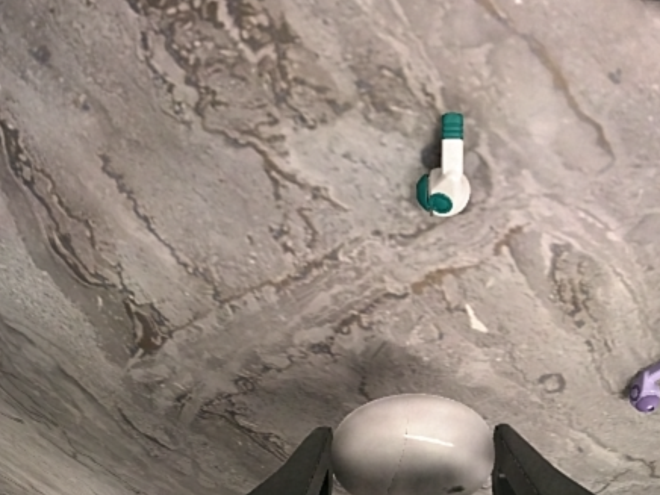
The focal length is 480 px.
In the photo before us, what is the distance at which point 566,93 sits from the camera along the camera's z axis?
12.6 cm

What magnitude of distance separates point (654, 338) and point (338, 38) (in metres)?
0.165

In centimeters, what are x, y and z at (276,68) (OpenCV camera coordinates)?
(-1.7, -5.3, 13.8)

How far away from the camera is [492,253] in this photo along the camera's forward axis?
0.157 m

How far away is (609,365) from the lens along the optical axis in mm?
174

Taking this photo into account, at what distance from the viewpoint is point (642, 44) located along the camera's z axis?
11.3 centimetres

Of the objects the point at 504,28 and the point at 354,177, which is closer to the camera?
the point at 504,28

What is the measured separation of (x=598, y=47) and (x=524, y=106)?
0.097ft

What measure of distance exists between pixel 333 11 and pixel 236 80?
3.6 cm

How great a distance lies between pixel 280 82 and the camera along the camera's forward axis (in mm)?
140

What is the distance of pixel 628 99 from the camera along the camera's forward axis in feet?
0.401

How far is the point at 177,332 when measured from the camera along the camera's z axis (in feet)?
0.652

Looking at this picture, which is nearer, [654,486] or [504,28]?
[504,28]

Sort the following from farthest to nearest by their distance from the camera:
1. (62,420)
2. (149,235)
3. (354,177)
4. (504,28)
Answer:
1. (62,420)
2. (149,235)
3. (354,177)
4. (504,28)

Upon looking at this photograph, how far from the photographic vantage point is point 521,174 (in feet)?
0.465

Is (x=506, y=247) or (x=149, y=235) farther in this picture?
(x=149, y=235)

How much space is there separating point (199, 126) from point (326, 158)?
0.141 ft

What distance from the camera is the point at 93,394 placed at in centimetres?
23.4

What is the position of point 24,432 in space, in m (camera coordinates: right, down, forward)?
(-0.219, 0.121, 0.277)

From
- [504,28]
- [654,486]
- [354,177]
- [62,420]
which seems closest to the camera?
[504,28]

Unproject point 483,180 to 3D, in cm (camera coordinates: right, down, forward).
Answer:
(4.8, -2.1, 14.5)

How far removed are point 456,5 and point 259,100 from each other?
2.54 inches

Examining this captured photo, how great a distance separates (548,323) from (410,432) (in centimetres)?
8.4
